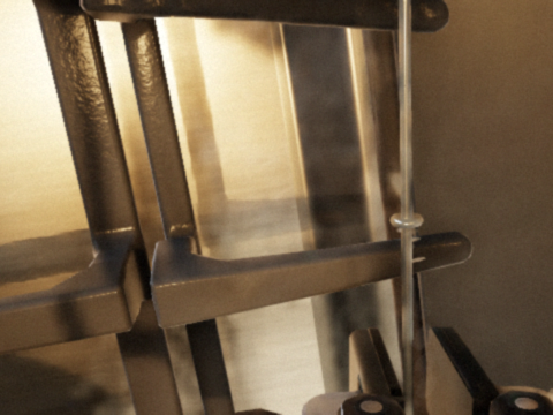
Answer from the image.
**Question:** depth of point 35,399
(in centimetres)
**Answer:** 24.5

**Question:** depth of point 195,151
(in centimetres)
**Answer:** 22.7

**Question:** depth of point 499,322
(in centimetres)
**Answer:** 21.4

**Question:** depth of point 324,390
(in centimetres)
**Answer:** 25.3

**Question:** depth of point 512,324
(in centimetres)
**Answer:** 21.5

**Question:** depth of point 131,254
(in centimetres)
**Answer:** 17.7

